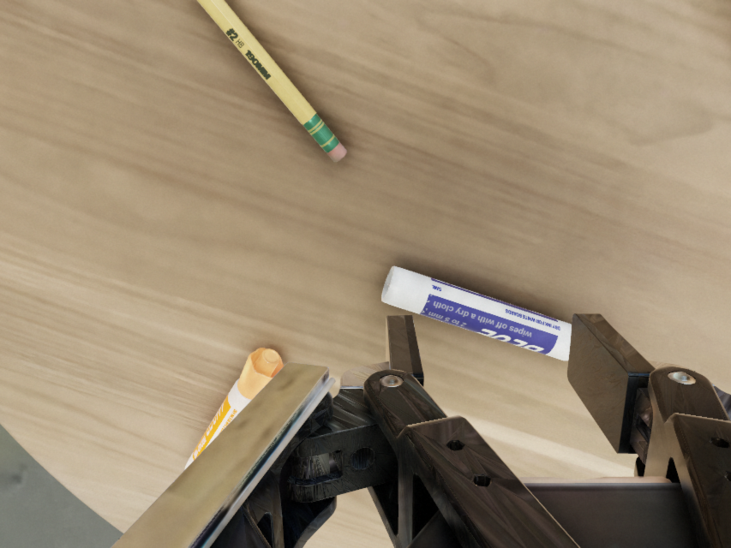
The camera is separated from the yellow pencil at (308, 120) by 213 millimetres.
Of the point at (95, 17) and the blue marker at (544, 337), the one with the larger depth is the blue marker at (544, 337).
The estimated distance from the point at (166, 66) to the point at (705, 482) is 212 millimetres.
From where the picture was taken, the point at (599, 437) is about 312 millimetres away.
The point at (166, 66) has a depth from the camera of 213 millimetres.
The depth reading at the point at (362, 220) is 245 millimetres.
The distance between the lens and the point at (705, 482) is 80 millimetres.
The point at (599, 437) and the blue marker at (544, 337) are 100 millimetres apart.
